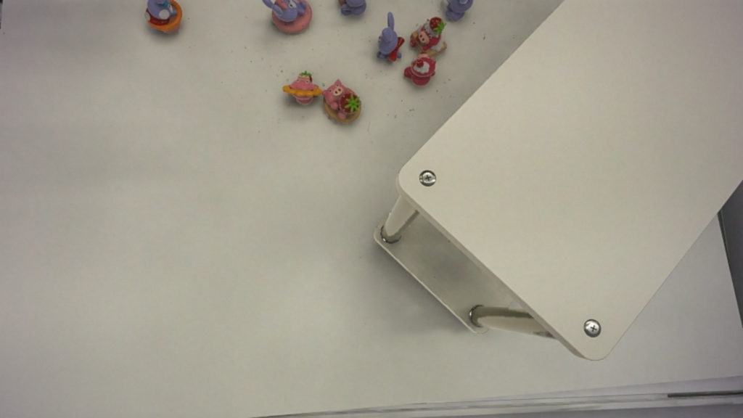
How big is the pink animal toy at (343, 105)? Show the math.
True span ≈ 6.4 cm
Edge pixels: (325, 90), (357, 118)
Span in pixels = √((357 − 325)² + (118 − 90)²) = 43 px
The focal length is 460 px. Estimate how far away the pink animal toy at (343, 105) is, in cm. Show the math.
Distance from the camera = focal length × true span ÷ span in pixels = 460 × 6.4 ÷ 43 = 68.5 cm
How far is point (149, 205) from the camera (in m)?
0.68
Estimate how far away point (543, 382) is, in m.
0.66
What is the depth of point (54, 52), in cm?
71.5
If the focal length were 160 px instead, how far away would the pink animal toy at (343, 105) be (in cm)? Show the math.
Distance from the camera = focal length × true span ÷ span in pixels = 160 × 6.4 ÷ 43 = 23.8 cm
